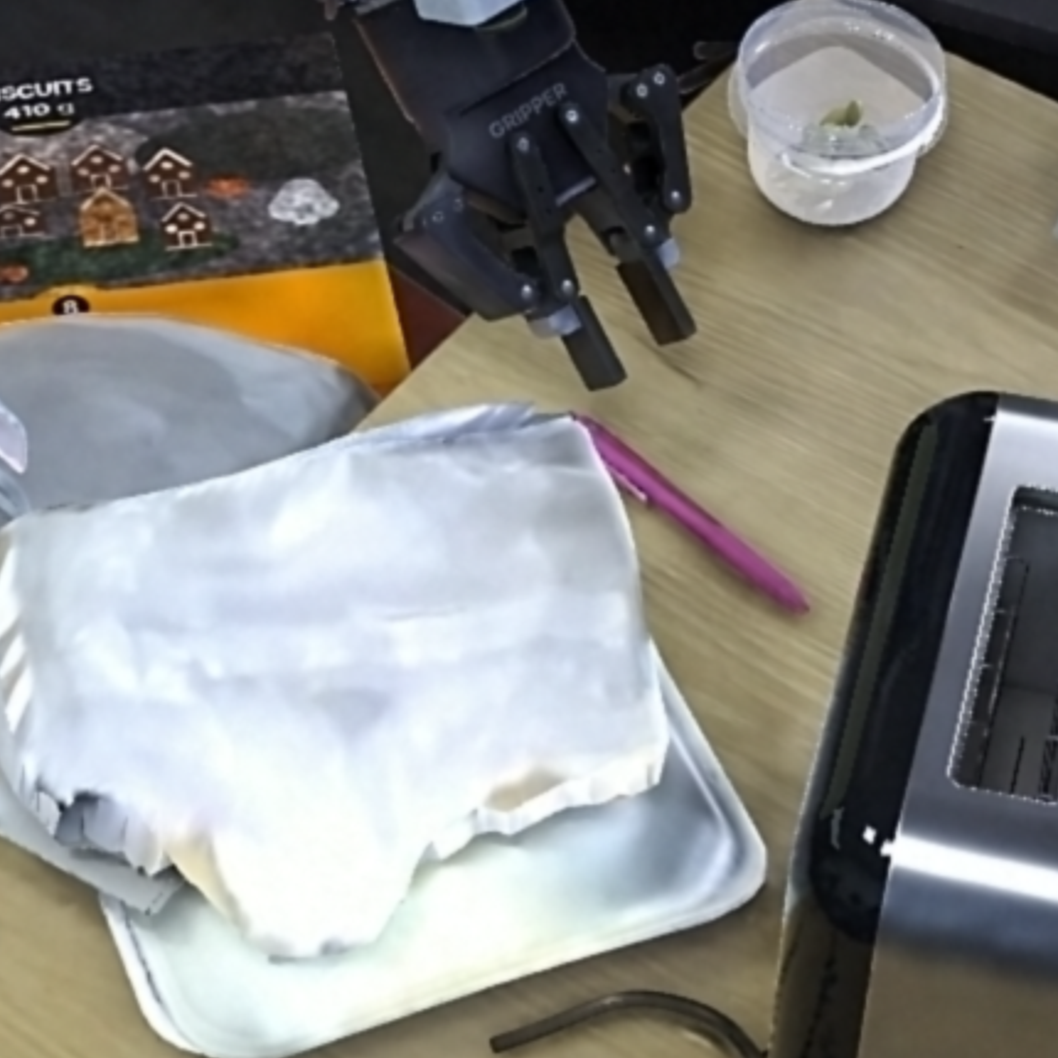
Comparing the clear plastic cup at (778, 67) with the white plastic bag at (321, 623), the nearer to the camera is the white plastic bag.
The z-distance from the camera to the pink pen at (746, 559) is 1.7m.
